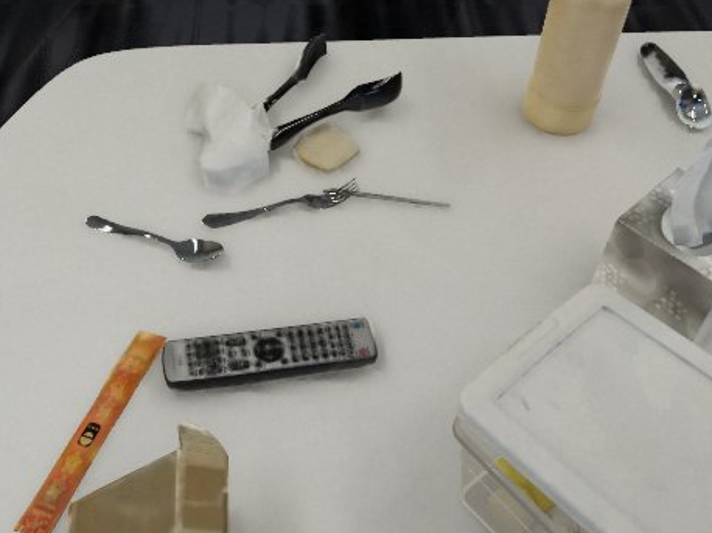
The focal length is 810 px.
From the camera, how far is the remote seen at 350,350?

0.782 meters

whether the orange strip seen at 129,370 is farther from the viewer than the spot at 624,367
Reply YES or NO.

YES

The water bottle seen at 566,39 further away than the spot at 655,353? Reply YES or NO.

YES

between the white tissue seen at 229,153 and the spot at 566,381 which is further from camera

the white tissue seen at 229,153

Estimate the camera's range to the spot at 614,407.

0.639 meters

